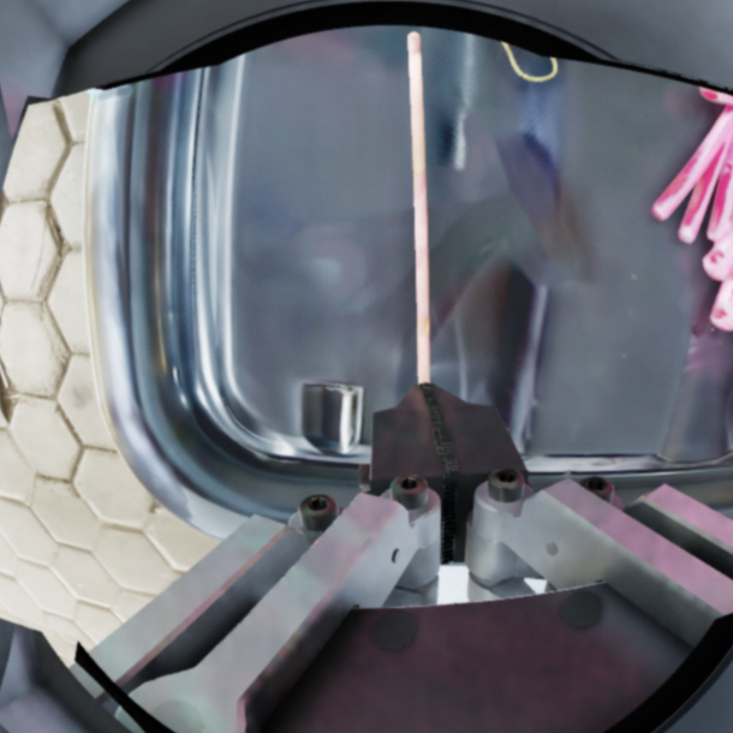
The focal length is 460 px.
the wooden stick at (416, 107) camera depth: 11 centimeters
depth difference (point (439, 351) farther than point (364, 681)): 13 centimeters
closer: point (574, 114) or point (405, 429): Point (405, 429)
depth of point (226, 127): 14 centimeters
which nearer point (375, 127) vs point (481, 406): Point (481, 406)
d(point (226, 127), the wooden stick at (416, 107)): 7 centimeters
